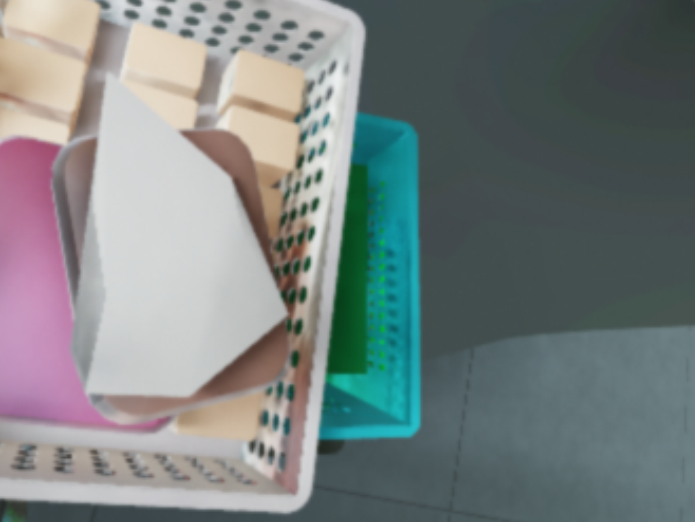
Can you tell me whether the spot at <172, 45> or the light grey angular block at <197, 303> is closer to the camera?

light grey angular block at <197, 303>

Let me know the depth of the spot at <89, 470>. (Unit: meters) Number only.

0.267

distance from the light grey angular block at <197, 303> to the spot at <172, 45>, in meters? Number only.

0.203

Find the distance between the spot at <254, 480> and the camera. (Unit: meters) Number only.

0.304

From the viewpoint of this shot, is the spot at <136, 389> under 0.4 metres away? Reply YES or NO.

YES

